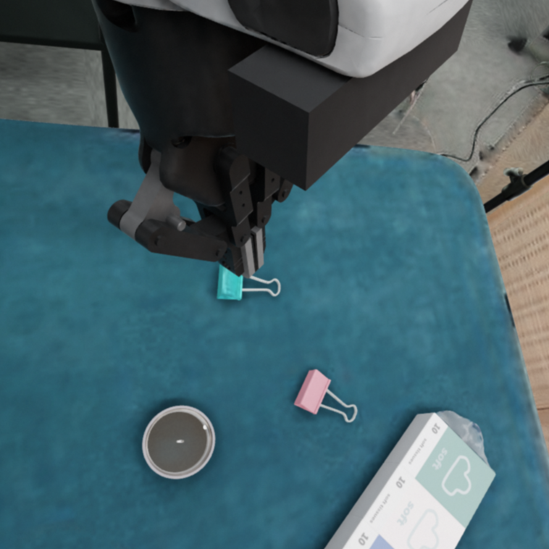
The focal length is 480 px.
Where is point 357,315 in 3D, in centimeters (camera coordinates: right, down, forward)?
(7.9, 3.9, 43.9)

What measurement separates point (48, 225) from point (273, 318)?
193mm

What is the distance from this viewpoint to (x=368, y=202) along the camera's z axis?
0.484 metres

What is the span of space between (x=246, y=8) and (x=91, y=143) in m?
0.344

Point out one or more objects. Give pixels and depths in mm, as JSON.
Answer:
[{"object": "long white pack", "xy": [401, 517], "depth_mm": 359}, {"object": "round silver metal container", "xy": [169, 434], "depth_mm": 359}, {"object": "teal binder clip", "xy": [231, 284], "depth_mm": 406}, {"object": "pink binder clip", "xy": [317, 392], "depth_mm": 395}]

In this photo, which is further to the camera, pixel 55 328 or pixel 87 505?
pixel 55 328

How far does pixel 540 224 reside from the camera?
97.2cm

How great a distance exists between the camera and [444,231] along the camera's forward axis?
0.498m

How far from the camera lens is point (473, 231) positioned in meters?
0.509

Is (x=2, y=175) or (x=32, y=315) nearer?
(x=32, y=315)

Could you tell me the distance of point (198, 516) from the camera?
1.153 ft

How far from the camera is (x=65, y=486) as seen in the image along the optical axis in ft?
1.109

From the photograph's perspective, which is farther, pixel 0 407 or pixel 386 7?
pixel 0 407

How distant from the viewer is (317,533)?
368mm

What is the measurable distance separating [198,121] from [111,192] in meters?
0.269

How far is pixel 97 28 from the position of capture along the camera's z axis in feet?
2.841

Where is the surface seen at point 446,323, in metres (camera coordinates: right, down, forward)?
(0.174, 0.050, 0.462)

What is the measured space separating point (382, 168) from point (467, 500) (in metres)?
0.330
